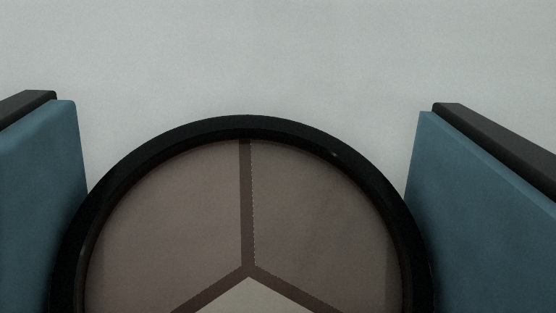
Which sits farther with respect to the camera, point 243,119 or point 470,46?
point 470,46

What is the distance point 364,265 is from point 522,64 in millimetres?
105

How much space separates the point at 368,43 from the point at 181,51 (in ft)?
0.185

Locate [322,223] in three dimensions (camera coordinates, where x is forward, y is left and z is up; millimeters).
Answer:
(62, -6, -10)

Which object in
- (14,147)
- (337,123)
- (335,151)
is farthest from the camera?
(337,123)

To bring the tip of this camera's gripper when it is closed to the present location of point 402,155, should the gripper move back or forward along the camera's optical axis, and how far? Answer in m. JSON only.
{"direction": "forward", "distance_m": 0.043}

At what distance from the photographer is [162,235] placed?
0.059m

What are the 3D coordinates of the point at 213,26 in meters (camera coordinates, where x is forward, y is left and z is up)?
(0.130, 0.019, 0.039)

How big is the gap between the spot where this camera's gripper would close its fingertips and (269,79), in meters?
0.059

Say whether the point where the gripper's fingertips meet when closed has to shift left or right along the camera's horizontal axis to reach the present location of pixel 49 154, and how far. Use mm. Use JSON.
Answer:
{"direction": "left", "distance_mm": 24}

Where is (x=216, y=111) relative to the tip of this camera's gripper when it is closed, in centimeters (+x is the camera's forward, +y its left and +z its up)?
(4.6, 1.2, 1.7)

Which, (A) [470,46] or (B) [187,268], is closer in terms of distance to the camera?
(B) [187,268]

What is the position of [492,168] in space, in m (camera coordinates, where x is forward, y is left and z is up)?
(0.046, -0.023, -0.001)

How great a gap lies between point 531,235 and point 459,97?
0.092m

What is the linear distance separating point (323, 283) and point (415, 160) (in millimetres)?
24

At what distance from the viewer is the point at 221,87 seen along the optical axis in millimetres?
118

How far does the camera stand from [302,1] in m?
0.138

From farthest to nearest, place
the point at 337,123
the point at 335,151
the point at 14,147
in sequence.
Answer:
the point at 337,123 → the point at 335,151 → the point at 14,147

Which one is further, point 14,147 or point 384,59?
point 384,59

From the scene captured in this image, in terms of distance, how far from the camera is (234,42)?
0.417 ft

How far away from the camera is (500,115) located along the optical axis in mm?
121

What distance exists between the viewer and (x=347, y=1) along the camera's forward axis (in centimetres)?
14.0

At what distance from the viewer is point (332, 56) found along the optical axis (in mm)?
127

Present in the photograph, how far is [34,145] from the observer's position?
0.161ft

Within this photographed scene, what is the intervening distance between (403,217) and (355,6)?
0.319 feet

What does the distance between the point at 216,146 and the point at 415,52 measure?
0.087 m

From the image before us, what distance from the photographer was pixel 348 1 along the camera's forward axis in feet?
0.460
